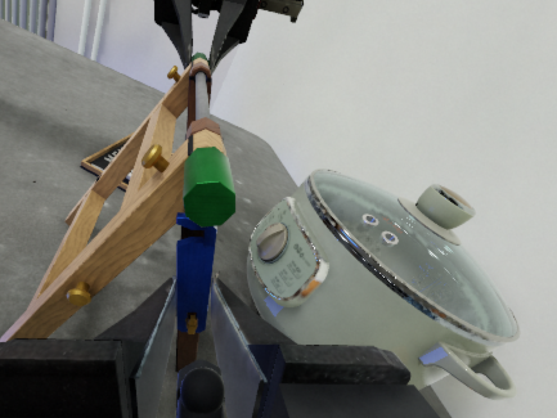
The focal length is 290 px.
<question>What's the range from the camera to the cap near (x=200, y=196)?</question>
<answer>8.1 cm</answer>
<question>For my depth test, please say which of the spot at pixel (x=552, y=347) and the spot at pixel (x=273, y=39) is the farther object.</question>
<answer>The spot at pixel (x=273, y=39)</answer>
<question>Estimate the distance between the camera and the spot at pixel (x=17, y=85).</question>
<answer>40.6 cm</answer>
